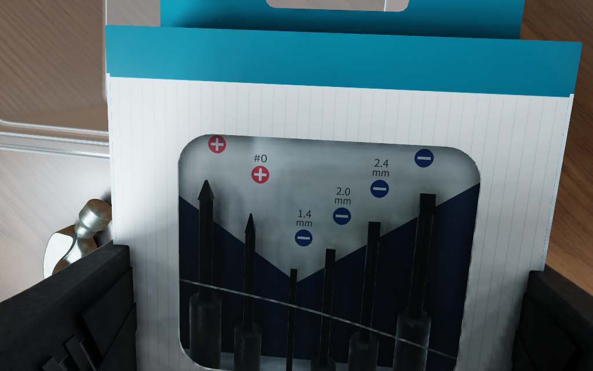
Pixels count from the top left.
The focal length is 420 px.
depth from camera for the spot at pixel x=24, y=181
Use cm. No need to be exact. 26
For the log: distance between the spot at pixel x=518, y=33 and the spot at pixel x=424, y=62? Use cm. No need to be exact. 3
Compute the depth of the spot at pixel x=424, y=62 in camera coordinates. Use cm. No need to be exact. 7
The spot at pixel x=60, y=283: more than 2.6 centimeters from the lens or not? Yes.
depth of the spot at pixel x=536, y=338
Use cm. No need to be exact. 7
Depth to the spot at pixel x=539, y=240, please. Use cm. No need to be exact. 7
